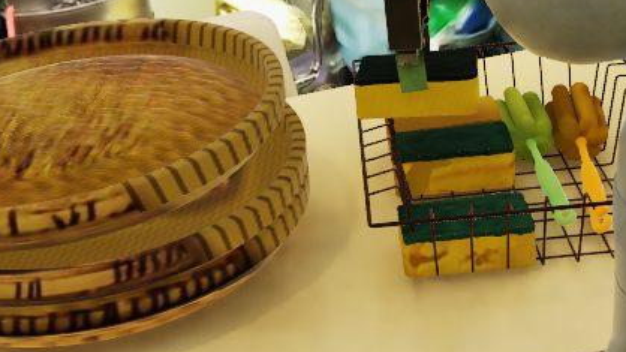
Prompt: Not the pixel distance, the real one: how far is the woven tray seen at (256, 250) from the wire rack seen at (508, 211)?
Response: 20.5 cm

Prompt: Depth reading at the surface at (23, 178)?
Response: 82.6 cm

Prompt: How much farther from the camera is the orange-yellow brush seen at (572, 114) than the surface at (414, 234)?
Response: 15.7 cm

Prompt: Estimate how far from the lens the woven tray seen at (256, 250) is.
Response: 84.5 cm

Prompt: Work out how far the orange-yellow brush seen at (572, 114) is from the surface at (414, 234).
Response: 25.0 cm

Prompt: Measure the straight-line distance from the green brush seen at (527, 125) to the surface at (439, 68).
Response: 13.1 cm

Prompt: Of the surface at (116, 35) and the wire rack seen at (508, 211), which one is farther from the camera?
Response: the surface at (116, 35)

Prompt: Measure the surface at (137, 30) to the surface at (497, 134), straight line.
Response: 39.3 cm

